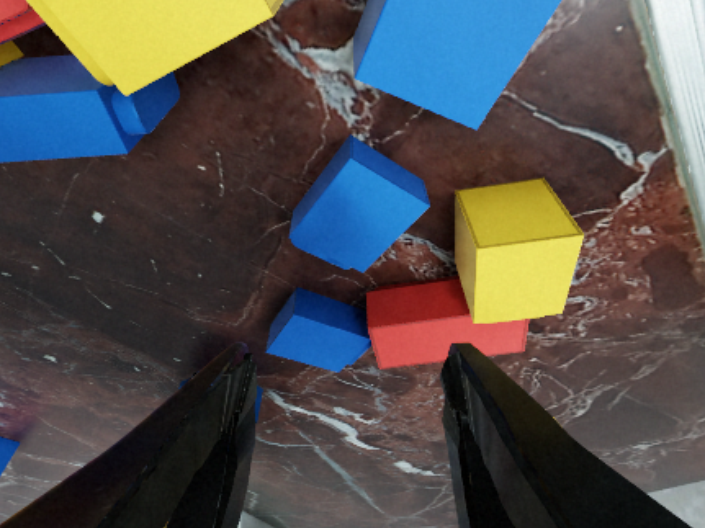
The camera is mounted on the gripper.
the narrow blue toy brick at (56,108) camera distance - 0.09m
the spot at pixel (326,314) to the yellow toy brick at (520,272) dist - 0.08m
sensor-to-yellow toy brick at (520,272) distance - 0.12m
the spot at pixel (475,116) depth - 0.09m
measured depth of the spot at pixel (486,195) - 0.13m
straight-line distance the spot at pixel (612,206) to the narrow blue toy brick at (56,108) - 0.18m
